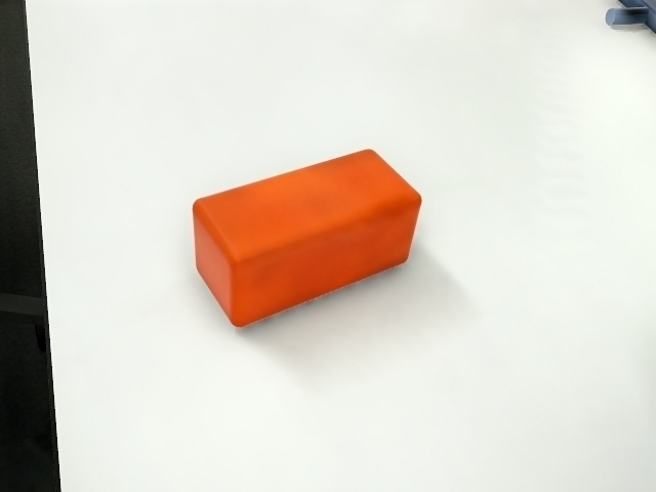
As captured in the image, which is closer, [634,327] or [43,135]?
[634,327]

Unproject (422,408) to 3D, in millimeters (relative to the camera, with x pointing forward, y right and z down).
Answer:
(180, 25, 43)

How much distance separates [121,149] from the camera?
24.9cm

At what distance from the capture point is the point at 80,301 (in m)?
0.20

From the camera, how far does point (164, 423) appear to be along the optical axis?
0.17 metres

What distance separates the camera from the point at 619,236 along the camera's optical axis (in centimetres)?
23.9

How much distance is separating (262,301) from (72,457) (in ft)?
0.20

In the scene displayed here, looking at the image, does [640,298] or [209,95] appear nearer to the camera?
[640,298]

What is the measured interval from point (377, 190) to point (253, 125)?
8.9 cm

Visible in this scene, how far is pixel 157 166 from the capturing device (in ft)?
0.80

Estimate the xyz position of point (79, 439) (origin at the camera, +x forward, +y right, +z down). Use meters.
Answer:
(0.164, -0.061, 0.047)

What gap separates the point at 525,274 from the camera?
22.1 centimetres

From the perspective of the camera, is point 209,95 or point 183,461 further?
point 209,95

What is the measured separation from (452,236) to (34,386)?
96.0 cm

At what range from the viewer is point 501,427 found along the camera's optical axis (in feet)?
0.58

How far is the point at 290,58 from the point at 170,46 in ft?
0.18

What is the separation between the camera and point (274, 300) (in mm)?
191
